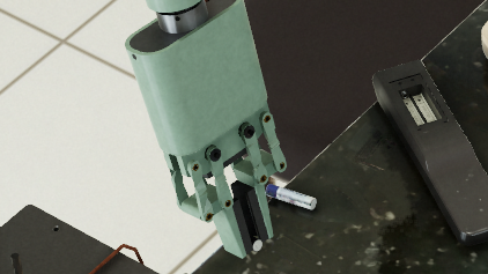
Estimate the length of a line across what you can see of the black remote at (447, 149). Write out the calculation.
Actual size ≈ 4.8 cm
Opposite edges: (417, 167), (467, 139)
Size in pixels = √((467 − 417)² + (167 − 139)²) = 57 px
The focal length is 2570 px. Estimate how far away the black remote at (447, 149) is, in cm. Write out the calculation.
Depth = focal length × actual size / size in pixels = 2570 × 4.8 / 57 = 216.4 cm
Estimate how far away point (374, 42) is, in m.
2.880
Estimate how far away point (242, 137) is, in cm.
196.4
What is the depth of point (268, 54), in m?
2.875
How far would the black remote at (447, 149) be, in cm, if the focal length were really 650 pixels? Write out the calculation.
Depth = focal length × actual size / size in pixels = 650 × 4.8 / 57 = 54.7 cm
